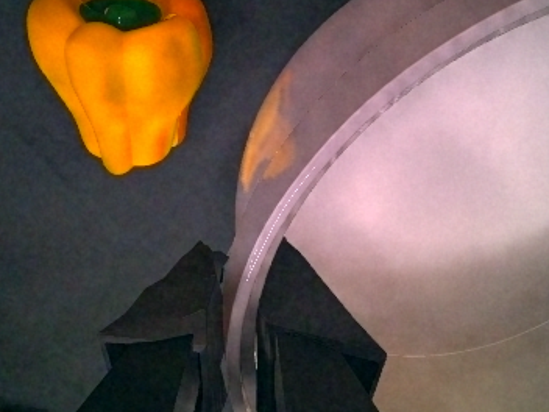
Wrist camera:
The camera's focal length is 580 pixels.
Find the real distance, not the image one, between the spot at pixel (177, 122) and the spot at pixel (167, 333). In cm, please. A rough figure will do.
They're about 12 cm apart.

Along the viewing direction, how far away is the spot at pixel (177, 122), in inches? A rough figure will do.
8 in from the camera.

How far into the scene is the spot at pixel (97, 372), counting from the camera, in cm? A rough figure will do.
Roughly 28 cm from the viewpoint.

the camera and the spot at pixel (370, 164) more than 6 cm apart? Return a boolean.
true

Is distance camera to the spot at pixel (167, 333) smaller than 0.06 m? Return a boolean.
false

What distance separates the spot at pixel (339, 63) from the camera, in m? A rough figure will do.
Its depth is about 0.09 m.

